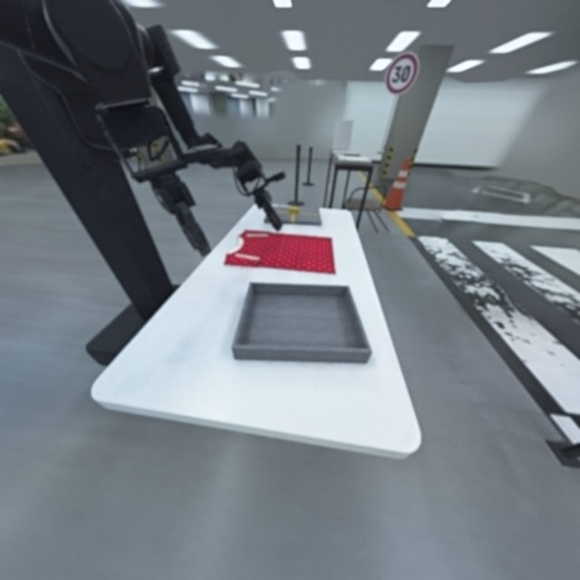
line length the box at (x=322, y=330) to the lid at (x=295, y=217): 749 mm.
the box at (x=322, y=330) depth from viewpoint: 495 mm.
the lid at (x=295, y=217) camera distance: 1064 mm.
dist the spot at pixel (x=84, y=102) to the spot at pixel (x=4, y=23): 442 mm.
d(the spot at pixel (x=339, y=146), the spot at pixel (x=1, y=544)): 3290 mm.
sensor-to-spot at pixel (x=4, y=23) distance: 219 mm.
